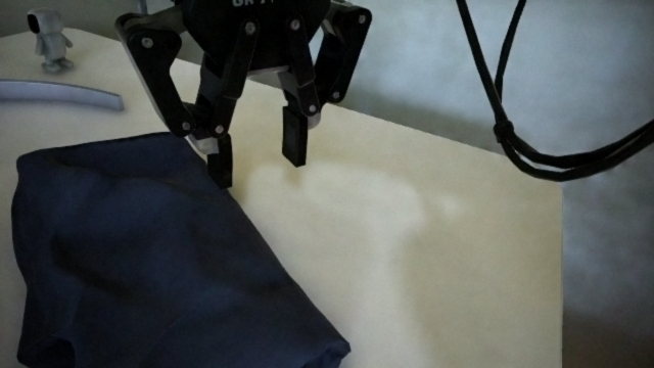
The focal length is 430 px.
**Question:** If I'm looking through this camera, how far away is the desk toy at column 50, row 34 (millimetres)?
**Answer:** 489 mm

**Question:** Compared with the point at column 142, row 299, is the point at column 545, row 234 farther from the camera?
**Answer:** Yes

**Question:** Based on this photo, what's the distance between the desk toy at column 50, row 34 and the point at column 251, row 359 (millimetres)?
**Answer:** 482 mm

**Question:** From the camera, how far is the point at column 220, row 35 (millimetres)?
**Answer:** 211 mm

**Question:** in the picture how much farther away the point at column 469, row 116 is than the point at column 119, row 161
(in millimetres)
**Answer:** 316 mm

